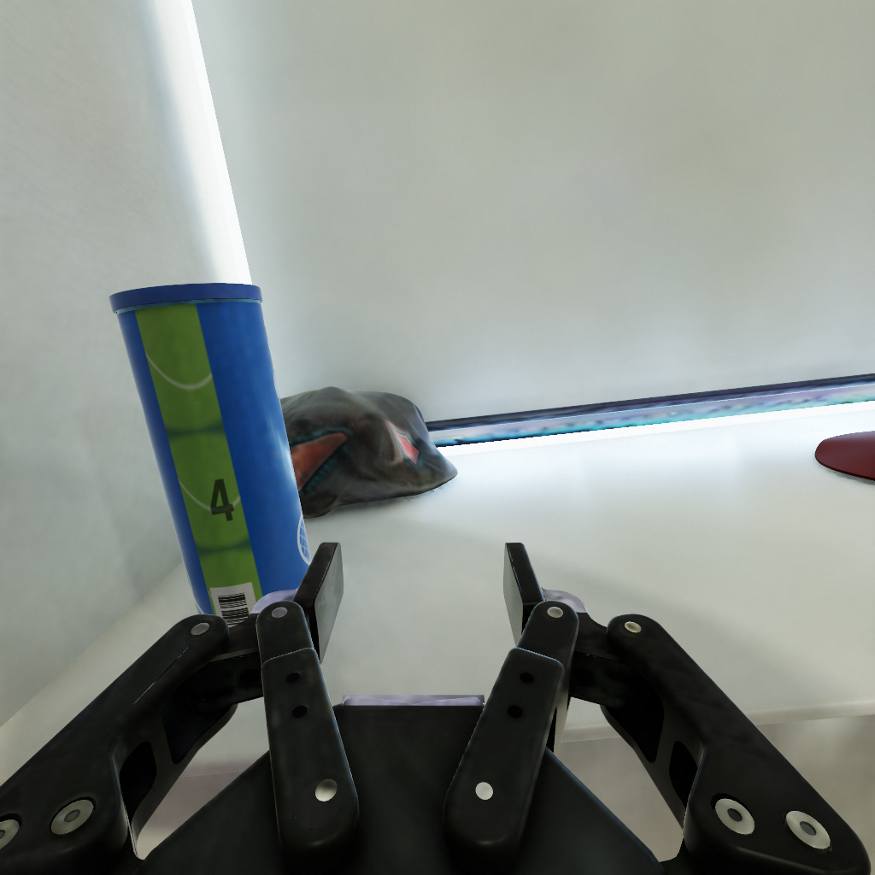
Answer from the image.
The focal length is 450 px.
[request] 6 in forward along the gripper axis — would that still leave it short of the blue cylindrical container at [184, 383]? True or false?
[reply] False.
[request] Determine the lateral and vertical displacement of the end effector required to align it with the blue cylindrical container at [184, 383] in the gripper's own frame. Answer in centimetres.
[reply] 12 cm to the left, 6 cm up.
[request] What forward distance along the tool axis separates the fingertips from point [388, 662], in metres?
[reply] 0.05 m.
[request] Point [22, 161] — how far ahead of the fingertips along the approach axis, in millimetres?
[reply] 169 mm.
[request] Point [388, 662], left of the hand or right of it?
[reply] Left.
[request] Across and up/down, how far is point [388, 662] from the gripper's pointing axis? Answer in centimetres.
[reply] 2 cm to the left, 9 cm down.
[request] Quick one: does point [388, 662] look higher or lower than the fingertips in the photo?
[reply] Lower.
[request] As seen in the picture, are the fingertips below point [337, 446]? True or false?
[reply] True.
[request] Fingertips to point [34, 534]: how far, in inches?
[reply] 10 in.
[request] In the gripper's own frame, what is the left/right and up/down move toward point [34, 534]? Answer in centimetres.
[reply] 23 cm to the left, 3 cm down.
